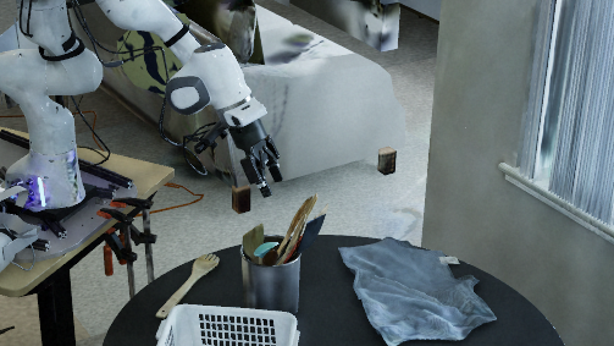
closer to camera (the wooden fork @ 205,267 vs point 437,237): the wooden fork @ 205,267
the black turner @ 305,243 camera distance: 2.45 m
real distance point 440,126 to the wooden spoon @ 300,212: 0.89 m
point 440,126 vs the blue gray cloth @ 425,300 nearer: the blue gray cloth @ 425,300
